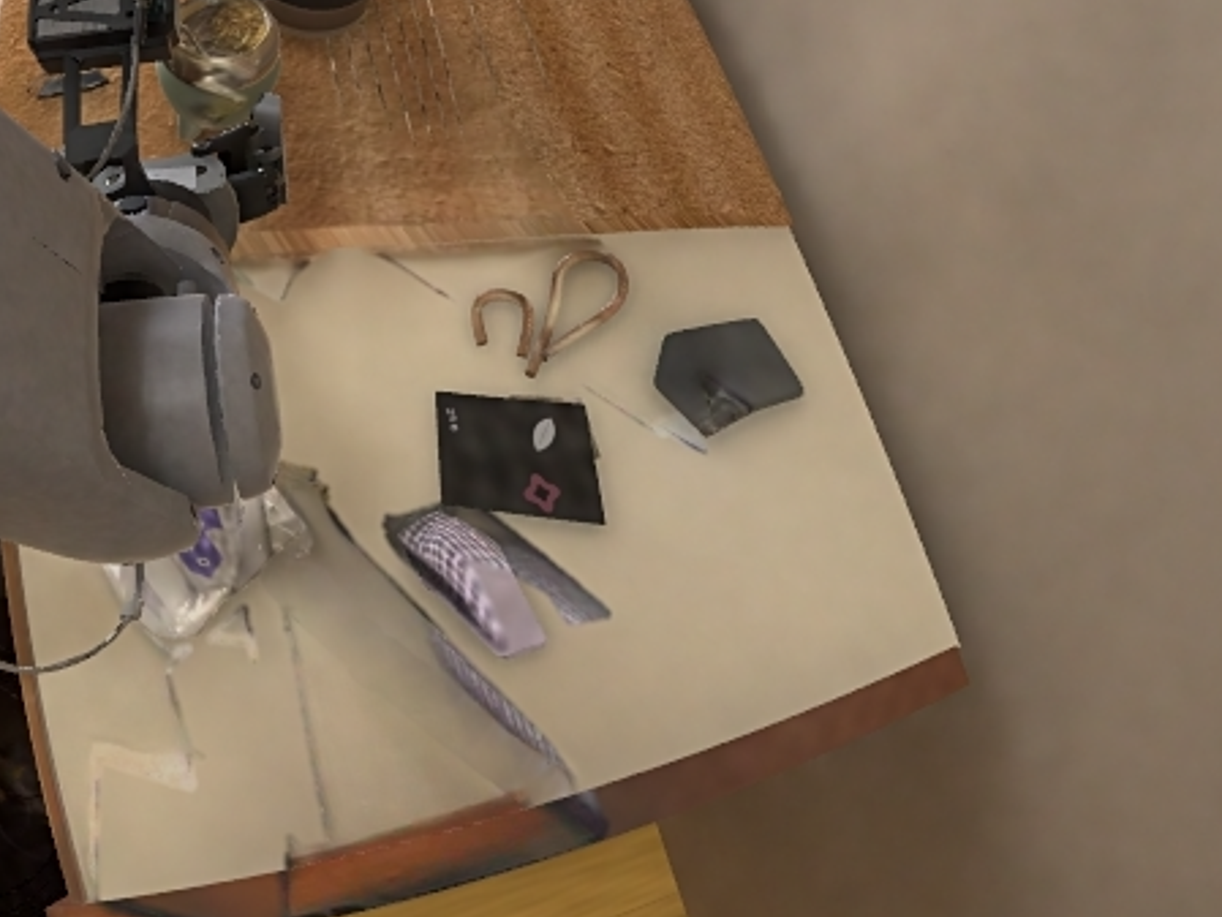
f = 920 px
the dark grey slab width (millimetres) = 71
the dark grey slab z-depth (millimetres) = 636
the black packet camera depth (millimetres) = 554
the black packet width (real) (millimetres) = 98
